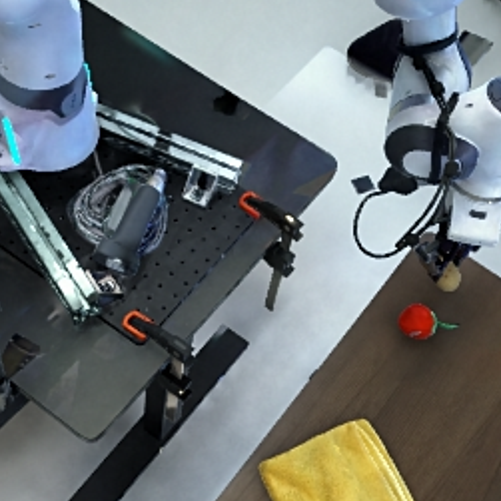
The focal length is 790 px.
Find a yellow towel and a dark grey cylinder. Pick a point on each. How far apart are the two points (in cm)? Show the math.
Yellow towel: at (338, 474), depth ≈ 105.1 cm
Dark grey cylinder: at (132, 204), depth ≈ 107.4 cm
Offset in the image plane ≈ 45.6 cm
Depth offset = 107.4 − 105.1 = 2.3 cm
Distance = √(offset in the image plane² + depth offset²) = √(45.6² + 2.3²) = 45.7 cm
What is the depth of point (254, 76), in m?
2.37
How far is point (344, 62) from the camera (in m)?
2.45
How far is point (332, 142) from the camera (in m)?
2.29
